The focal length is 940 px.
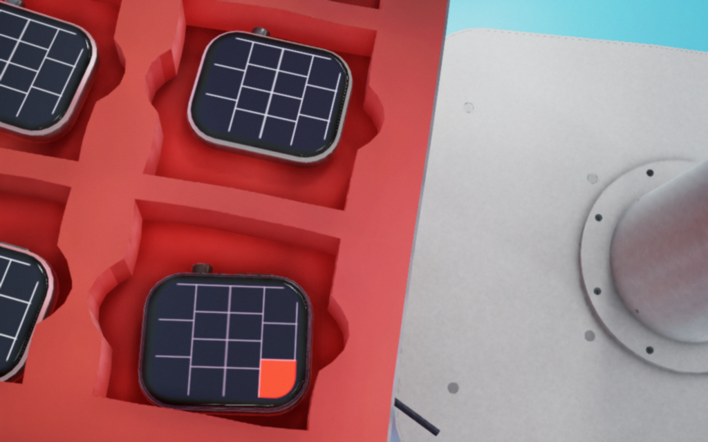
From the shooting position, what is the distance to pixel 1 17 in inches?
12.01

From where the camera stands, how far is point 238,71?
0.31m

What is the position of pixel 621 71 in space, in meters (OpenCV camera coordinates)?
(0.327, -0.183, 1.149)

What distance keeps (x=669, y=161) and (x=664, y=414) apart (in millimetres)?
296

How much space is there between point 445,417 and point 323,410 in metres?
0.78

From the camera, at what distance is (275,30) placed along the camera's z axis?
32.3 cm

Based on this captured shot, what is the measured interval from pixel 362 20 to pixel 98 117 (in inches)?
3.60

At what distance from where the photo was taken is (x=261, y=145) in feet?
0.99

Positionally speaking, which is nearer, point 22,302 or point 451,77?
point 22,302

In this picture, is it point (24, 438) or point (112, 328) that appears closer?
point (24, 438)

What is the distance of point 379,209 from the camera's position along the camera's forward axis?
0.29m

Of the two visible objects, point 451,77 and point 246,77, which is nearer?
point 246,77

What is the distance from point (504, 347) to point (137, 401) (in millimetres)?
807

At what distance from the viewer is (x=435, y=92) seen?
305 mm

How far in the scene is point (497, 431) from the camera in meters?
1.03

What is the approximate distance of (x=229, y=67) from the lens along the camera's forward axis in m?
0.31

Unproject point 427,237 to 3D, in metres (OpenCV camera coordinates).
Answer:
(0.084, 0.019, 1.074)

